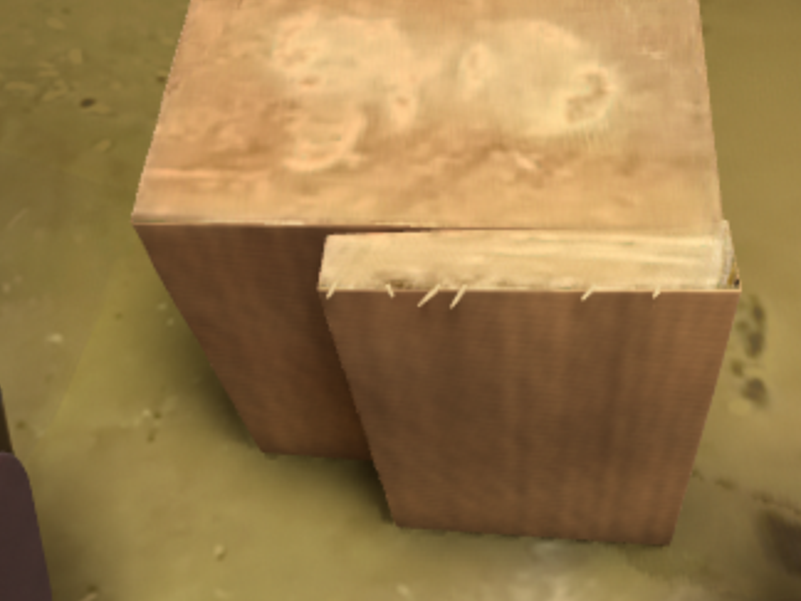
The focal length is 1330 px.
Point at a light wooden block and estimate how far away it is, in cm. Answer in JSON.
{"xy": [473, 268], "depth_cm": 16.0}
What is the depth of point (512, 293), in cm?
15.7
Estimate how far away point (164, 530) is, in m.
0.227
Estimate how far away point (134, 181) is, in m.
0.266
